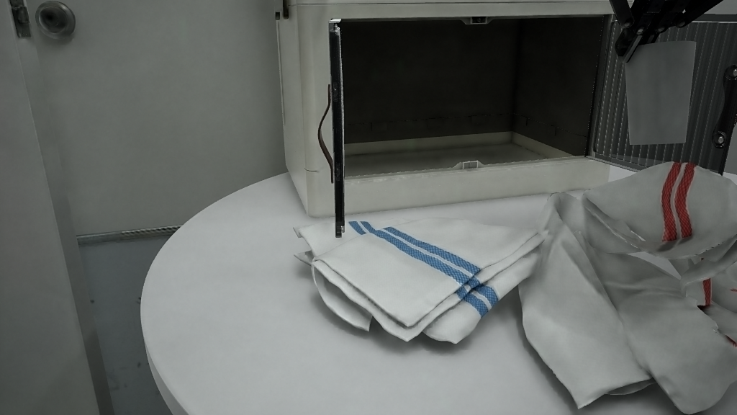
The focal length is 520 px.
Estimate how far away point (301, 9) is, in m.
0.615
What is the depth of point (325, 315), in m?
0.472
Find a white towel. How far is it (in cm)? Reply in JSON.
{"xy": [403, 282], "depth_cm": 43.7}
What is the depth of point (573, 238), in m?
0.449
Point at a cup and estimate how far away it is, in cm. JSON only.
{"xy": [664, 100], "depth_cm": 52.4}
